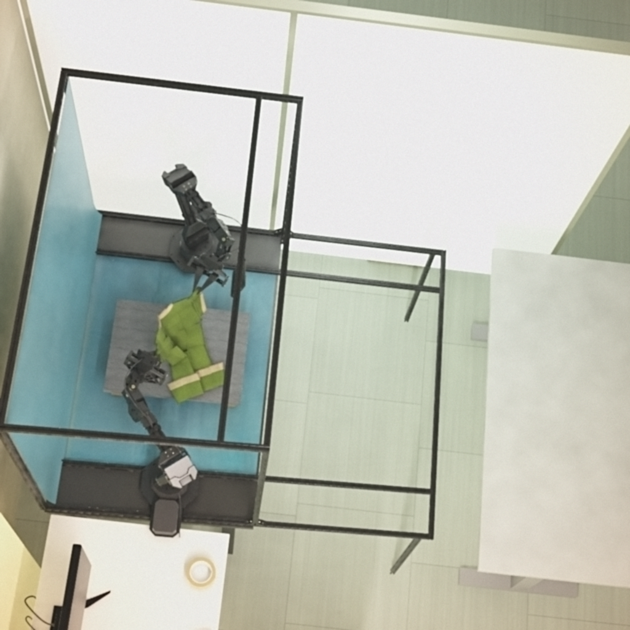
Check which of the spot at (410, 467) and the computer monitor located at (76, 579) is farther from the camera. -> the spot at (410, 467)
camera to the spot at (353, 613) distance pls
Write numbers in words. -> five hundred nine centimetres
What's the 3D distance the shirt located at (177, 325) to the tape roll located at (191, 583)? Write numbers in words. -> ninety-two centimetres
